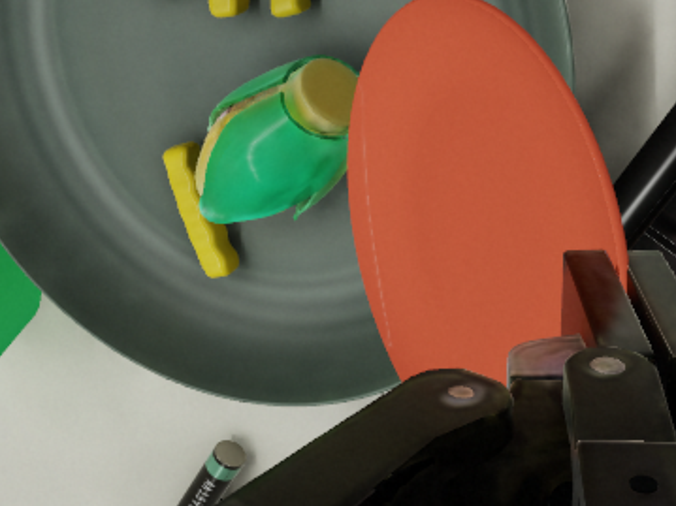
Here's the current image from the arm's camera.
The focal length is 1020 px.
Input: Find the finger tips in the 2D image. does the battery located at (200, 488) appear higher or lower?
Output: The battery located at (200, 488) is lower in the 2D image.
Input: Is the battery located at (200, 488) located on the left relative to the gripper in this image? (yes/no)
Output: yes
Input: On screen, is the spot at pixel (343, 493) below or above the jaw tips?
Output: In the 2D image, the spot at pixel (343, 493) is below the jaw tips.
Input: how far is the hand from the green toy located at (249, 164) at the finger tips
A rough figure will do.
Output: The green toy located at (249, 164) is 18 cm away.
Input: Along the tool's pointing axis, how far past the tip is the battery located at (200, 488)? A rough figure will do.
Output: Around 22 cm to go.
